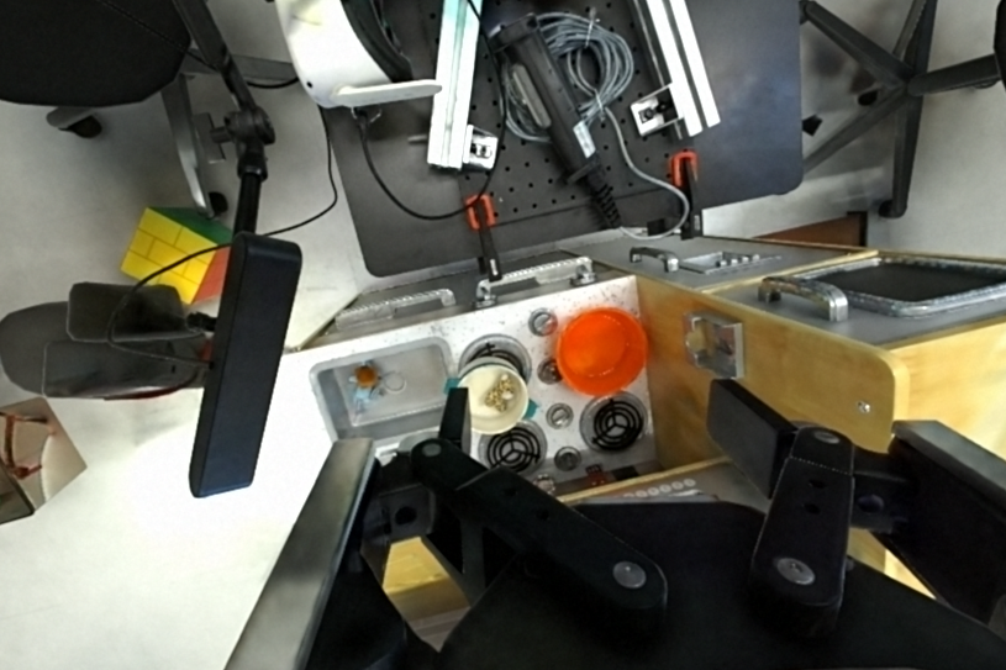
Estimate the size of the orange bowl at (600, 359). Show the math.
Actual span: about 15.5 cm
Edges: (557, 351), (648, 351)
Apparent span = 648 - 557 = 91 px
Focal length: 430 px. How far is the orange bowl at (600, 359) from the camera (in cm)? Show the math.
Distance from the camera = focal length * actual span / apparent span = 430 * 15.5 / 91 = 73.2 cm
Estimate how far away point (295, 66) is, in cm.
35.6
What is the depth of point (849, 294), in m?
0.443
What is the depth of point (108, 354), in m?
1.041
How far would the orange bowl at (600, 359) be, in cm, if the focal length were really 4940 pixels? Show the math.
Distance from the camera = focal length * actual span / apparent span = 4940 * 15.5 / 91 = 841.4 cm
